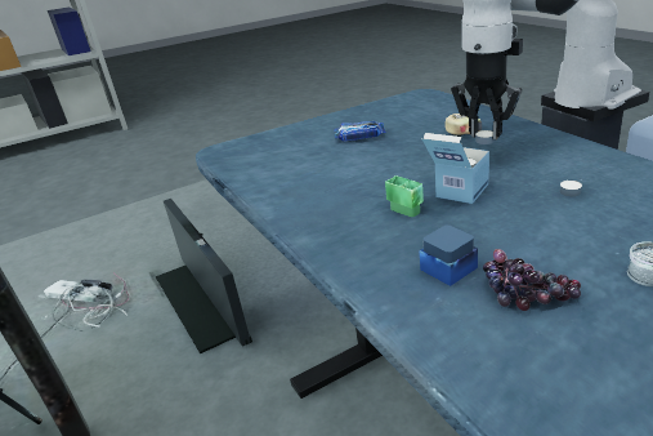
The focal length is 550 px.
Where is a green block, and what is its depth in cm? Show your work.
Location: (406, 194)
Edge pixels: (386, 190), (422, 201)
Size in pixels = sqrt((422 - 386)^2 + (201 - 190)^2) = 38 px
Actual size ≈ 6.8 cm
Distance from the camera = focal length * actual size / size in pixels = 550 * 6.8 / 38 = 98.4 cm
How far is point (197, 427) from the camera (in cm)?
156.7
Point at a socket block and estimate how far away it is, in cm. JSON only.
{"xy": [63, 288], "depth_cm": 217.2}
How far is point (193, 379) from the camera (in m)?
1.73
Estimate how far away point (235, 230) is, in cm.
252.8
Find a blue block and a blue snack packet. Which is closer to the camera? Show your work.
Blue block: pixel (451, 257), depth ≈ 77.7 cm
Blue snack packet: pixel (372, 129), depth ≈ 129.7 cm
Compare the depths: 77.7 < 129.7
Closer: blue block
